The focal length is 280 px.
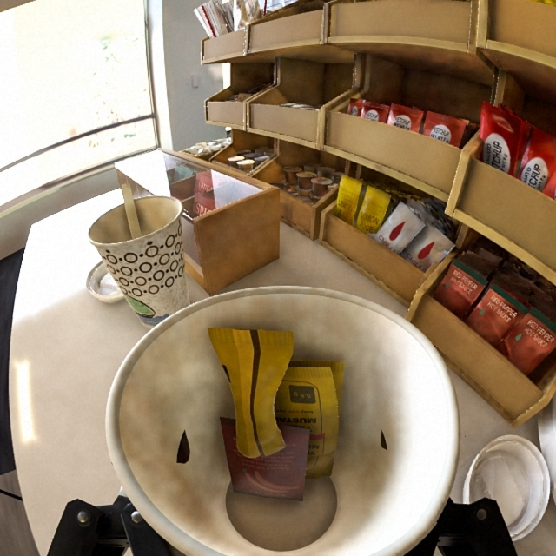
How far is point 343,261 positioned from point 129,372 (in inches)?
12.57

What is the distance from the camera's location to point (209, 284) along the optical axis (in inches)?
11.51

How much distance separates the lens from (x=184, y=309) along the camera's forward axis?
0.08 metres

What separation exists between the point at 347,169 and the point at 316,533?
1.270 ft

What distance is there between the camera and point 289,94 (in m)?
0.40

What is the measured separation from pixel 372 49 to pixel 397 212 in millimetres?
182

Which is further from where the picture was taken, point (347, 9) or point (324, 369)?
point (347, 9)

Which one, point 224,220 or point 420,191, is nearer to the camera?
point 224,220

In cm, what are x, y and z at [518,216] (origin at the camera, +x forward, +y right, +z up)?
(13.5, 16.1, 4.1)

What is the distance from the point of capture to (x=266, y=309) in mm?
96

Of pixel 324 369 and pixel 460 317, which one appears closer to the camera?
pixel 324 369

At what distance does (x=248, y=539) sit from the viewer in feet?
0.30

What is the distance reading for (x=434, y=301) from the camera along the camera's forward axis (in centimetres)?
22.8

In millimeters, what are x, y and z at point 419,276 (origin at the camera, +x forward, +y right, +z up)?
(262, 145, 1)

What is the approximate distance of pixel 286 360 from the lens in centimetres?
8.7

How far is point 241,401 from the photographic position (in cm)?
9.2

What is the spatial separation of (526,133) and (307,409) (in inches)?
9.06
